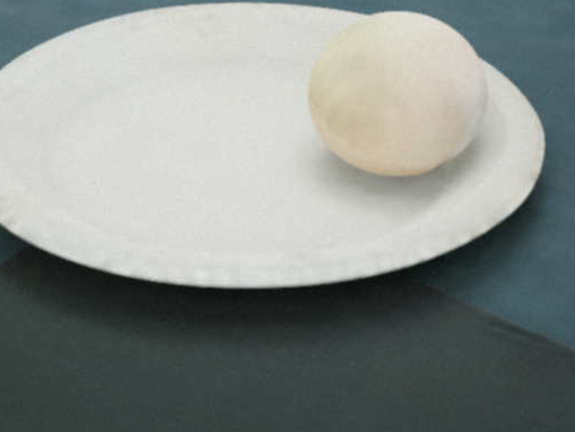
Prompt: Which lies at a shorter distance from the camera: the point at (34,385) or the point at (565,5)?
Response: In the comparison between the point at (34,385) and the point at (565,5), the closer to the camera is the point at (34,385).

Prompt: Please tell me the depth of the point at (280,321) as seen from the camera.
Response: The picture puts the point at (280,321) at a depth of 361 millimeters.

Prompt: Tell me the distance from the viewpoint to the point at (138,85).
Response: The point at (138,85) appears at a camera distance of 486 millimeters.

Prompt: Work out how far the point at (523,373) is from the camera's viewpoint.
Response: Looking through the camera, the point at (523,373) is about 342 millimeters away.

